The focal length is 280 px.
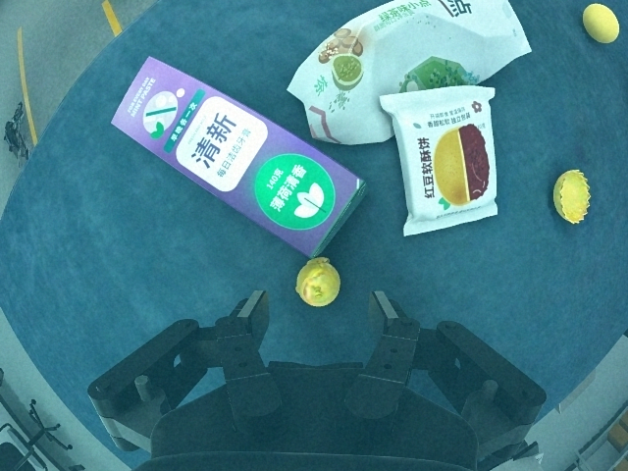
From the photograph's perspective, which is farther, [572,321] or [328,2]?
[572,321]

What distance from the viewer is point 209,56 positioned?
0.576 ft

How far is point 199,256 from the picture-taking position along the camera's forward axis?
0.20 metres

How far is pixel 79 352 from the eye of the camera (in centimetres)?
23.1

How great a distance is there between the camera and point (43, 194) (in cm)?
19.8

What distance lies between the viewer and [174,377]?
83 mm

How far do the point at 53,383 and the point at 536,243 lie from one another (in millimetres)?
658

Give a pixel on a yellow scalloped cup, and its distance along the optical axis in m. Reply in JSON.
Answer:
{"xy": [567, 186], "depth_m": 0.179}

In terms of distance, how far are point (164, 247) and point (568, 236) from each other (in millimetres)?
376

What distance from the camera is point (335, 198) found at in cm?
15.9

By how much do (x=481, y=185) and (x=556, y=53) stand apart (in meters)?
0.20

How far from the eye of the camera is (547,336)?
21.0cm

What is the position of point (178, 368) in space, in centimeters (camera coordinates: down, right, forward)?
(5.8, -5.9, 10.0)

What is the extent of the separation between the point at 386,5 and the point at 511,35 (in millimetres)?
99

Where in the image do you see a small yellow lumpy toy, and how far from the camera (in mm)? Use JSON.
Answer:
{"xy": [320, 286], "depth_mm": 173}

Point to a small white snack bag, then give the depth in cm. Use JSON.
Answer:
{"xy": [458, 168], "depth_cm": 15.9}

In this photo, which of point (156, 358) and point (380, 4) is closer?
point (156, 358)

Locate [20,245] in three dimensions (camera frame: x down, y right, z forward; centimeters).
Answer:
(1.3, -38.2, 21.1)

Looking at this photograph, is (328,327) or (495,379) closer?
(495,379)

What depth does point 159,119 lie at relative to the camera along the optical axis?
0.499 feet
